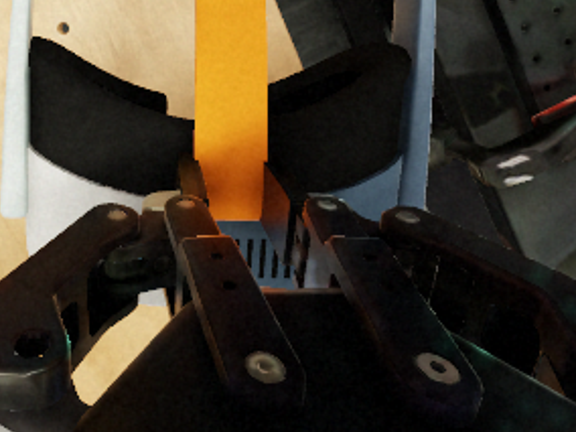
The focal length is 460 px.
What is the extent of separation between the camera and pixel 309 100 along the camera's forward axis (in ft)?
0.809

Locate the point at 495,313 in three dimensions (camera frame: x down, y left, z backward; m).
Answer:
(0.019, -0.042, -0.130)

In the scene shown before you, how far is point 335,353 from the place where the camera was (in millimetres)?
90

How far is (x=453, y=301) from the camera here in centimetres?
13.7

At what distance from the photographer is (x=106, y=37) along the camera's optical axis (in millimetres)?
303

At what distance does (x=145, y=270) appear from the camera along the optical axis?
120mm

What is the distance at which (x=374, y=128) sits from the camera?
190 millimetres

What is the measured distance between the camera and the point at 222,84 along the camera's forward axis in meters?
0.154

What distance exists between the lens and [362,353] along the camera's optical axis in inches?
3.60

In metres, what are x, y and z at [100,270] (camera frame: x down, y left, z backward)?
(0.014, 0.049, -0.117)

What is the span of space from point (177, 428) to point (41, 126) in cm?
12.9

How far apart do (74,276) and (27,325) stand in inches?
0.67

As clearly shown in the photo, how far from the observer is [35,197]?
0.538 ft

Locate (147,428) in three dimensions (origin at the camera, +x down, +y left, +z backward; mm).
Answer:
(29, 21, -69)
